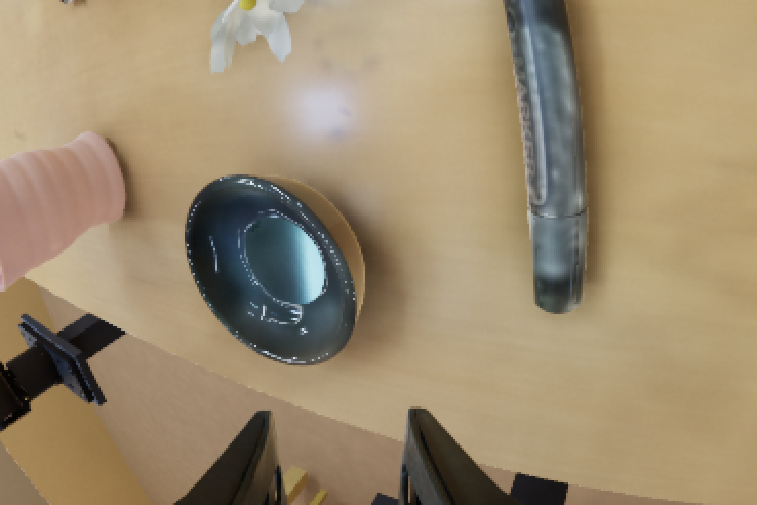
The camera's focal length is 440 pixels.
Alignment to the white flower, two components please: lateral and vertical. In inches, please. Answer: 1 inch left, then 4 inches up
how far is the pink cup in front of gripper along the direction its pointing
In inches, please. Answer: 5 inches
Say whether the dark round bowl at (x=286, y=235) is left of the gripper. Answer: yes
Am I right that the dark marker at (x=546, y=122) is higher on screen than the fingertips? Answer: yes
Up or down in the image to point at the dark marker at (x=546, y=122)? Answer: up
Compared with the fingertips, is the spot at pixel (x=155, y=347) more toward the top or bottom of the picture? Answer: top
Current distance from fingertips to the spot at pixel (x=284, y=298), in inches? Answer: 5 inches
